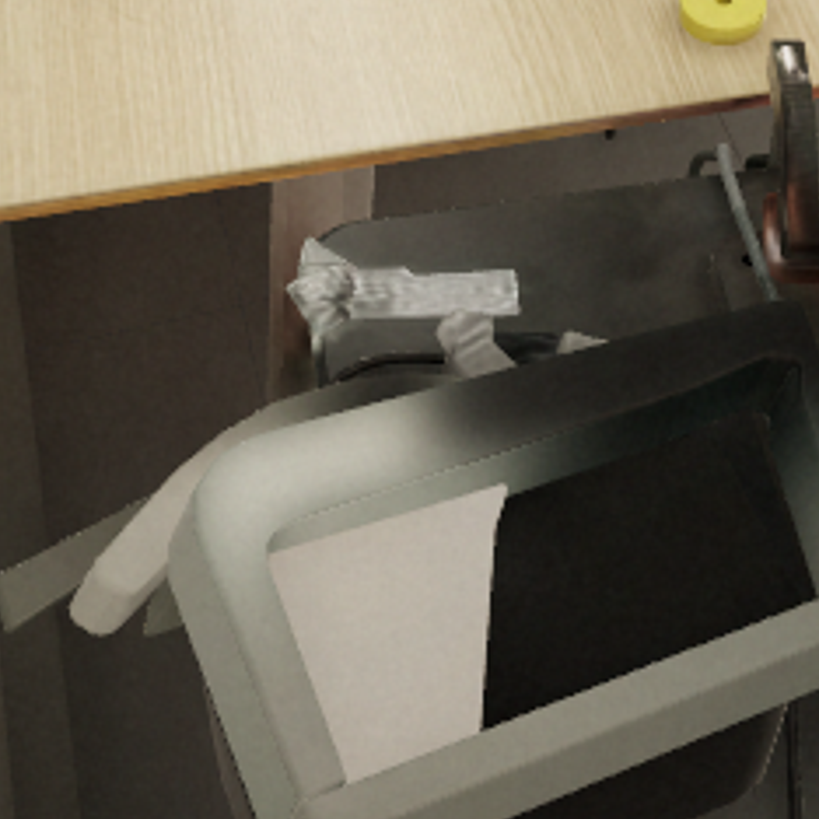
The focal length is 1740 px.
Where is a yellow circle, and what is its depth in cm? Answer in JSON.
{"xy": [729, 15], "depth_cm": 72.5}
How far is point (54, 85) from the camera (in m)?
0.696
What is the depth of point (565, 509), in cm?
51.1
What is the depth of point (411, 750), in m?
0.449
